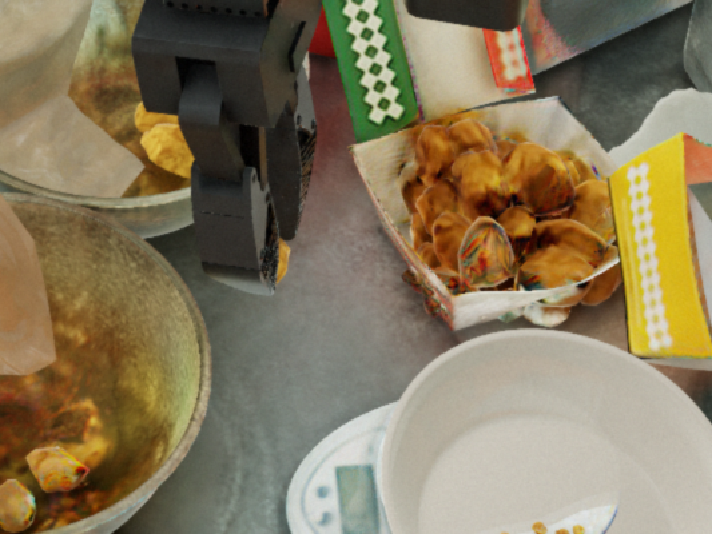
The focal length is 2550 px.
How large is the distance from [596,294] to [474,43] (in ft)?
0.465

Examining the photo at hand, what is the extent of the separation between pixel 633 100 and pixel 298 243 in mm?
213

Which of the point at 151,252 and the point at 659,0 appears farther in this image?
the point at 659,0

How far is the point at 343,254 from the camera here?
1299 mm

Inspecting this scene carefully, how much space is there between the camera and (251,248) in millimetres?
1073

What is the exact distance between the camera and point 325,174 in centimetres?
133.2

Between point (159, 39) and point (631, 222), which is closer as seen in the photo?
point (159, 39)

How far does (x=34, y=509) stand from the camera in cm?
117.3

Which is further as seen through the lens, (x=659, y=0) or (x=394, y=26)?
(x=659, y=0)

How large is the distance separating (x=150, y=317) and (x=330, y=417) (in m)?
0.102

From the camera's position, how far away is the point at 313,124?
1.128 m

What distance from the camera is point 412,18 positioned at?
4.180ft

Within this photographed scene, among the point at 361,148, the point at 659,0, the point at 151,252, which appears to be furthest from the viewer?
the point at 659,0

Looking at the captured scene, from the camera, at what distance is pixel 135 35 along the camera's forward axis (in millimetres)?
1005

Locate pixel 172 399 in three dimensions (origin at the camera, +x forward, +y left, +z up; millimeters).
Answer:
(1190, 86, -62)

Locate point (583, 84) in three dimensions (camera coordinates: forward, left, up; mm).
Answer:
(1388, -124, 99)

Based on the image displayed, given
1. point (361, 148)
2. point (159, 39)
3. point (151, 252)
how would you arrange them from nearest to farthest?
point (159, 39), point (151, 252), point (361, 148)

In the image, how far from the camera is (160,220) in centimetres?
124.0

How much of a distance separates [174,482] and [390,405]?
0.360 feet

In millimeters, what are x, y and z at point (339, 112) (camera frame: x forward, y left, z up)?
(1360, 9, 82)

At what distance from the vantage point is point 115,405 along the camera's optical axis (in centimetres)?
121.8

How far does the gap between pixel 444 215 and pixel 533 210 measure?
0.045 m

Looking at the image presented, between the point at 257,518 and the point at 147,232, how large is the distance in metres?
0.158
